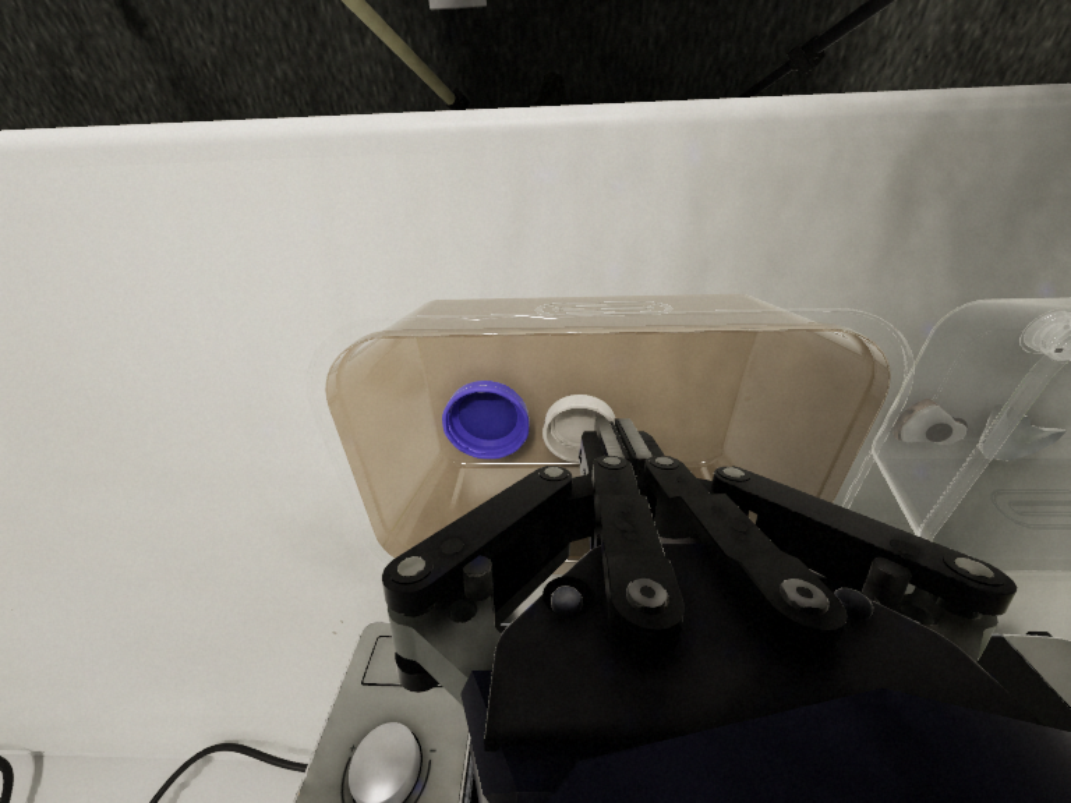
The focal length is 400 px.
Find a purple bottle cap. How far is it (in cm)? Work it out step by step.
Location: (472, 423)
Endpoints: (442, 419), (528, 419)
Span in the image = 528 − 442 = 86 px
Physical span ≈ 3.9 cm
Depth = focal length × physical span ÷ span in the image = 400 × 3.9 ÷ 86 = 18.1 cm
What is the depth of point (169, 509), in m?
0.235
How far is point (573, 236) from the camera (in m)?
0.149
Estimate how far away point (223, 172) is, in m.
0.141
